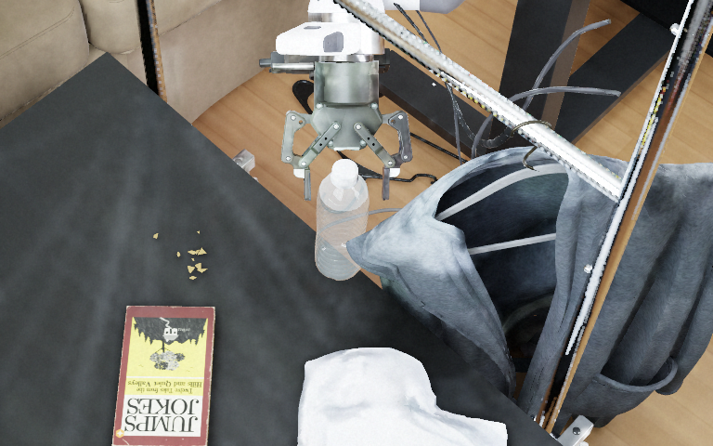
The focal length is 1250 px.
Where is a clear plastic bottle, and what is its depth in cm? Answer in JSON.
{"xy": [347, 212], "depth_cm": 143.8}
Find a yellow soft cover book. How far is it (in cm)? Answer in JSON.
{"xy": [175, 339], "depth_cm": 148.8}
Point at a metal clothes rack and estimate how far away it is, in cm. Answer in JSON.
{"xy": [622, 227], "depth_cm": 116.7}
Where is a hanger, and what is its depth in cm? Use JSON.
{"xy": [525, 172], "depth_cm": 125.7}
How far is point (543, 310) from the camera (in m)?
1.888
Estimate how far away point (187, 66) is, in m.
2.143
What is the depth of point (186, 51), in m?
2.117
